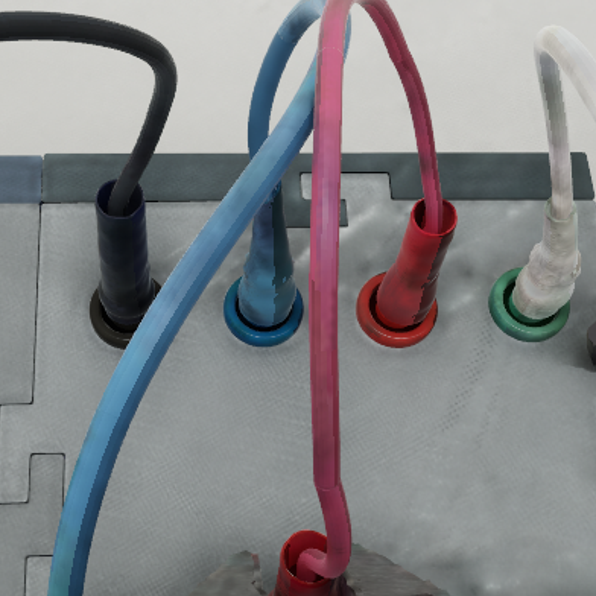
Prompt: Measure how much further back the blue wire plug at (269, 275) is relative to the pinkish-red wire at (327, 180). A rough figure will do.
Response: ~8 centimeters

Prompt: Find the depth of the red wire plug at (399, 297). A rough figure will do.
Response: ~17 centimeters

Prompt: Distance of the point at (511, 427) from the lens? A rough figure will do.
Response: ~18 centimeters

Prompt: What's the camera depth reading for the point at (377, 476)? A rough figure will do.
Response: ~17 centimeters

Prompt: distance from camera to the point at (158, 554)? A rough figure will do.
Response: ~16 centimeters

